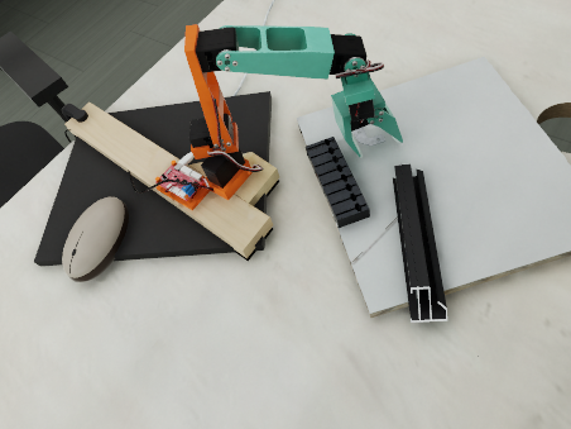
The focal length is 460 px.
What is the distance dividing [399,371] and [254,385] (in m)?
0.143

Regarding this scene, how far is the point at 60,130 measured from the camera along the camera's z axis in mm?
1900

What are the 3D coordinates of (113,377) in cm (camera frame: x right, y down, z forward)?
(-18.5, 17.5, 49.3)

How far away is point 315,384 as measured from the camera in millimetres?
450

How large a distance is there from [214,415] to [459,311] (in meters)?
0.264

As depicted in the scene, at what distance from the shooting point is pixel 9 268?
1.965 ft

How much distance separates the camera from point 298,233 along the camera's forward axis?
1.789 ft

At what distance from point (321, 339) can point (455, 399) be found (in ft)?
0.444

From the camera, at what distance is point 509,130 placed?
0.548m

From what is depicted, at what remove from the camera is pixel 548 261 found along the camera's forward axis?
467 mm

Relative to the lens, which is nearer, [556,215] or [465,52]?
[556,215]

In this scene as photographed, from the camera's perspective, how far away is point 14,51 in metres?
0.982

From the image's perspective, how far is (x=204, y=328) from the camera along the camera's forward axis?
0.503 meters

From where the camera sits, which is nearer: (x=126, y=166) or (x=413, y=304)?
(x=413, y=304)

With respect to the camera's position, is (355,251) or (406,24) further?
(406,24)

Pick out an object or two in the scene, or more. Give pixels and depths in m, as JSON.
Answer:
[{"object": "black slotted holder", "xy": [342, 203], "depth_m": 0.517}, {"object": "black profile", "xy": [413, 234], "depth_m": 0.470}, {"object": "mouse", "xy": [97, 233], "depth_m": 0.549}]

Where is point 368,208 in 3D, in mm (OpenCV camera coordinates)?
(91, -7, 507)

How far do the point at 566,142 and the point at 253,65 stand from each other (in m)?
1.329
